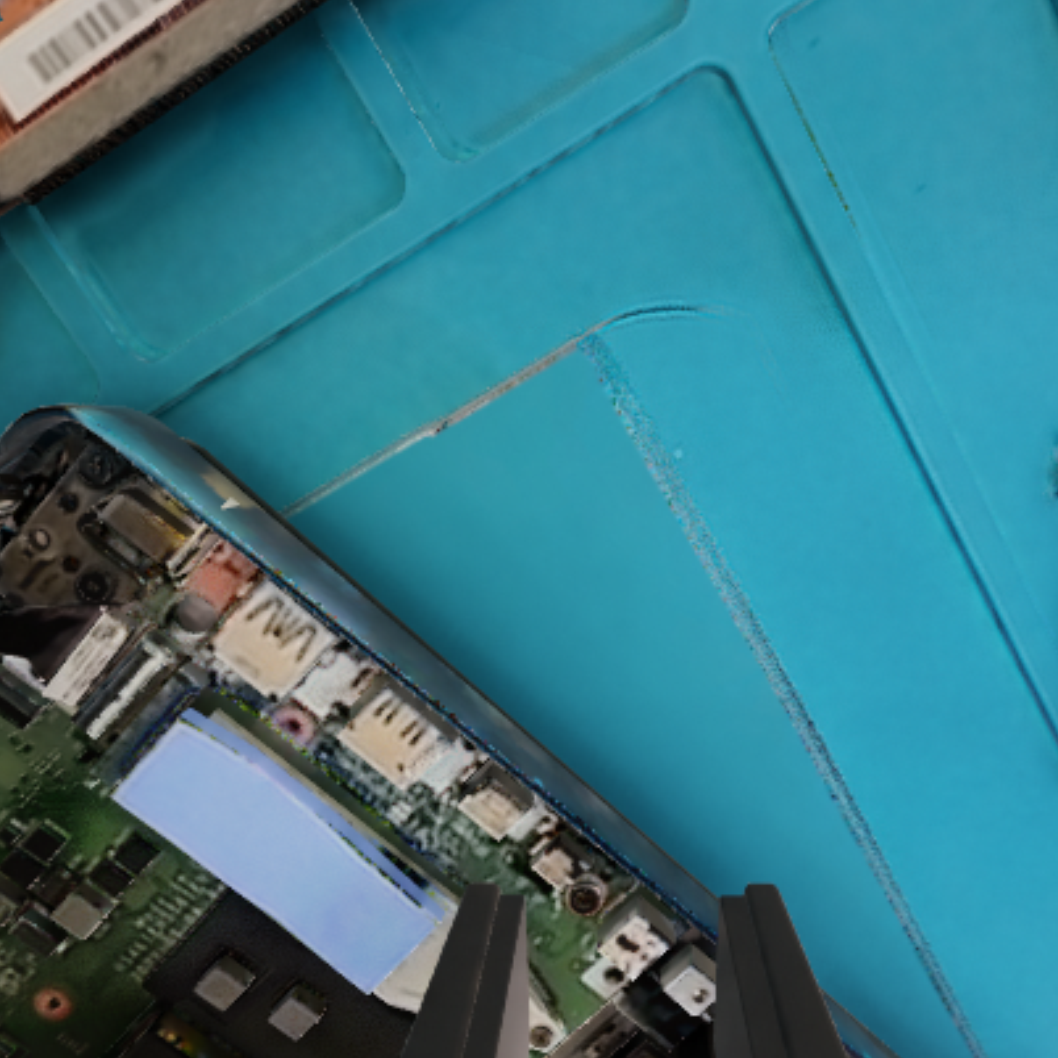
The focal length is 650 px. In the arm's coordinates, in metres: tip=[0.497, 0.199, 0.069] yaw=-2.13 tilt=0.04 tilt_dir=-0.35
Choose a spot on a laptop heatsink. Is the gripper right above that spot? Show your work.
Laptop heatsink: pixel (67, 77)
Where the gripper would land: (621, 781)
Offset right in the picture: about -0.078 m
Offset up in the picture: about 0.114 m
Picture right, in the arm's axes = (cos(yaw), sin(yaw)) = (cos(-2.13), sin(-2.13)) = (-0.531, -0.848)
Picture up, in the arm's axes = (-sin(yaw), cos(yaw)) = (0.848, -0.531)
Move = offset right * picture right + offset up * picture up = -0.078 * (-0.531, -0.848) + 0.114 * (0.848, -0.531) = (0.138, 0.006) m
Target = tip + move = (0.497, 0.199) + (0.138, 0.006) = (0.635, 0.205) m
Distance to move = sqrt(0.138^2 + 0.006^2) = 0.138 m
Lined up (within 0.02 m)? 0.138 >= 0.02, so no
